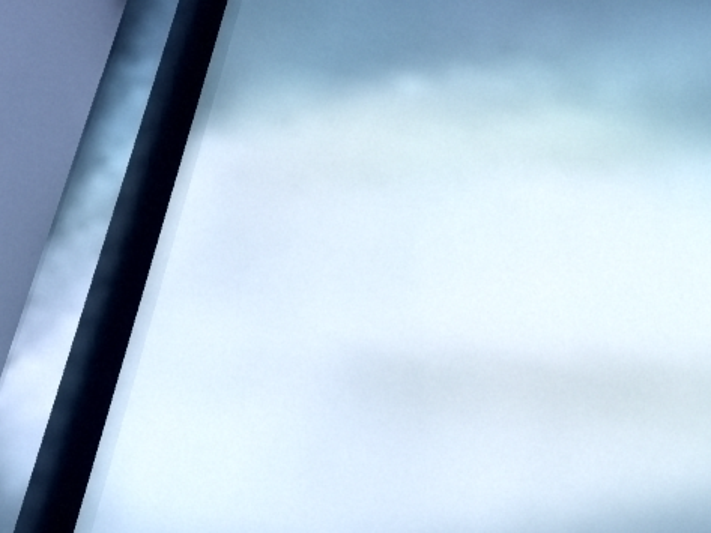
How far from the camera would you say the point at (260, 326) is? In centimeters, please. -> Maybe 19.5cm.
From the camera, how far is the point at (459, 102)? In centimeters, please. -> Roughly 21.5cm from the viewpoint.
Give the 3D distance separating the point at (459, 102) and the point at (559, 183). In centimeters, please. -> 2.3cm
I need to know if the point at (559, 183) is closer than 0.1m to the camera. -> no
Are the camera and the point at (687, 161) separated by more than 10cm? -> yes
